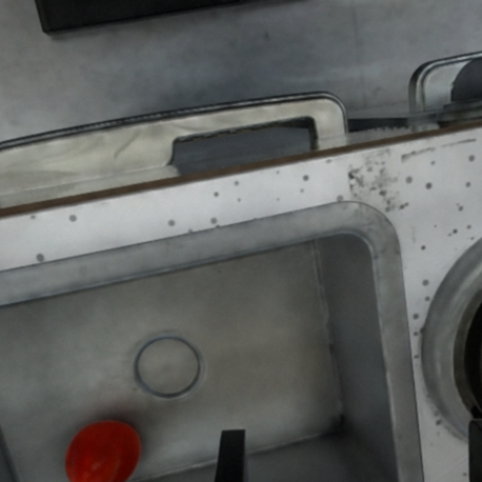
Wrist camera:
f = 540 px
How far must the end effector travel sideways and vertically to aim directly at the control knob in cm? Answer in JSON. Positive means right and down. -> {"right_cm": 9.7, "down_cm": -12.8}
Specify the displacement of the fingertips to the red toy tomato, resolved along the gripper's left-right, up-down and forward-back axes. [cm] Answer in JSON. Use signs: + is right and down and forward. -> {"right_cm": -10.8, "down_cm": 7.3, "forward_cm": 13.1}
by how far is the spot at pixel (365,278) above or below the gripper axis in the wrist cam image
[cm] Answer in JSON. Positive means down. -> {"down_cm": -2.9}
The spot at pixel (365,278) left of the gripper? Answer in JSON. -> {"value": false}
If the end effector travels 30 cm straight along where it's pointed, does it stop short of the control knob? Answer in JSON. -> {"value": false}
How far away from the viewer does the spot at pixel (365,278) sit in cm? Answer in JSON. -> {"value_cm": 26.8}
